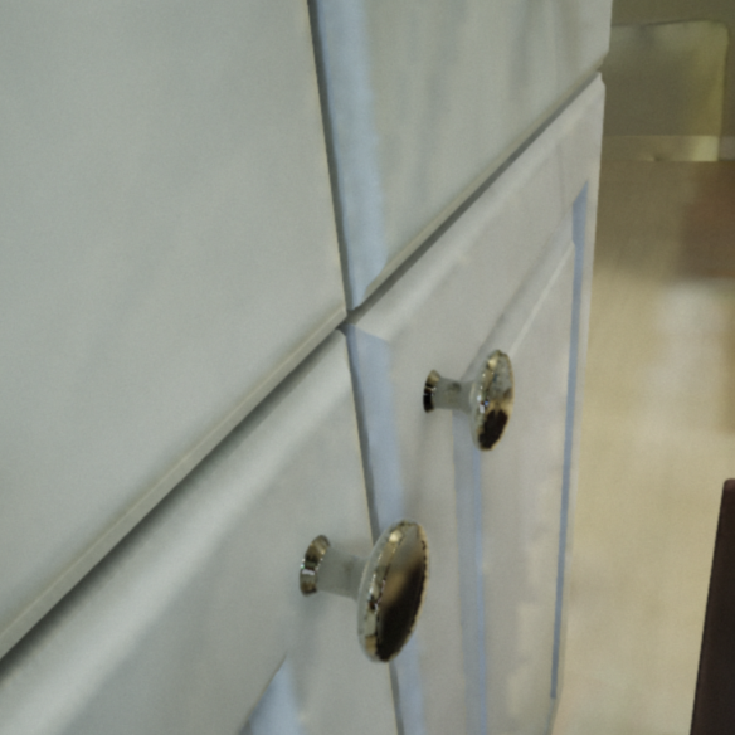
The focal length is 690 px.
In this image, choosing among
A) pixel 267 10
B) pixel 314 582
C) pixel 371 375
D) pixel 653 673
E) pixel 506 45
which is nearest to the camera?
pixel 267 10

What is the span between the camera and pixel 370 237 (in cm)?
16.2

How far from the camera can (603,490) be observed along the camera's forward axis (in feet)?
3.79

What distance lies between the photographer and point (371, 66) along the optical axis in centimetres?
14.7

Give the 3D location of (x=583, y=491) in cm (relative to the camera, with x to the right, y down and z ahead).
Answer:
(35.9, 20.7, 115.7)

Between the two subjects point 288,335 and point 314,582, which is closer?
point 288,335

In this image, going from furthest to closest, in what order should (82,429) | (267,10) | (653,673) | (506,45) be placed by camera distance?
1. (653,673)
2. (506,45)
3. (267,10)
4. (82,429)

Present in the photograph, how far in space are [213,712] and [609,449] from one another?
1.21 m

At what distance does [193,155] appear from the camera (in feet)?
0.33

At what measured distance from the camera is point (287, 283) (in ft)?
0.42

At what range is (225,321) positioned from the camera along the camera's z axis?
0.11m

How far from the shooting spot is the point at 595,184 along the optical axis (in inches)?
17.94

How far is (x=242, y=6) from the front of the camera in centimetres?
10.7

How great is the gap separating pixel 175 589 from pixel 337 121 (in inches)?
3.83

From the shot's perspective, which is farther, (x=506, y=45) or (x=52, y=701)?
(x=506, y=45)

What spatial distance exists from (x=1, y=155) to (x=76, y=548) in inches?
1.96

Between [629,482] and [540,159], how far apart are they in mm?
973

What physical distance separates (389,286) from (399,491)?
6.1 cm

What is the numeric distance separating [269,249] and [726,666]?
50.7cm

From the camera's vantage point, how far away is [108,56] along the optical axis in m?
0.09

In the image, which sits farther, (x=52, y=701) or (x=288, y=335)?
(x=288, y=335)

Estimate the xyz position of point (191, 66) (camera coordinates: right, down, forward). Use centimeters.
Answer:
(-2.5, -4.3, 9.9)

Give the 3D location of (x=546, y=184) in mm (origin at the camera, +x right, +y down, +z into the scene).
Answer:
(83, -85, 324)
